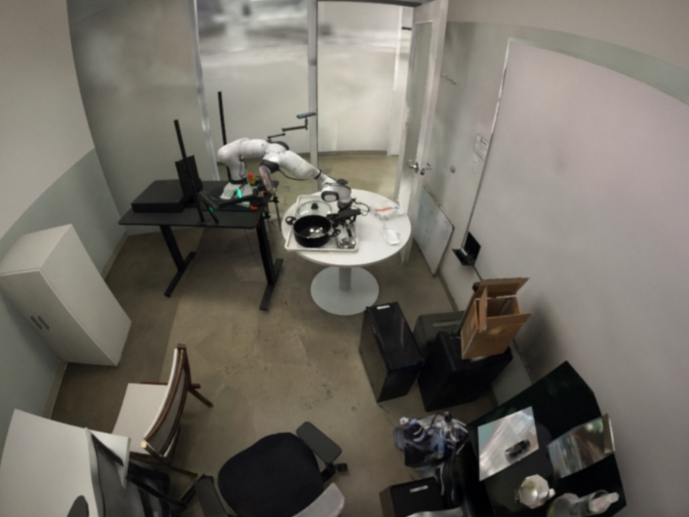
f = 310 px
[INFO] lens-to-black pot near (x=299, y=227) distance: 2.01 metres
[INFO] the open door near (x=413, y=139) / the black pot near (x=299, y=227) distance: 1.29 metres
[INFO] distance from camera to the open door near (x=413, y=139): 2.45 metres
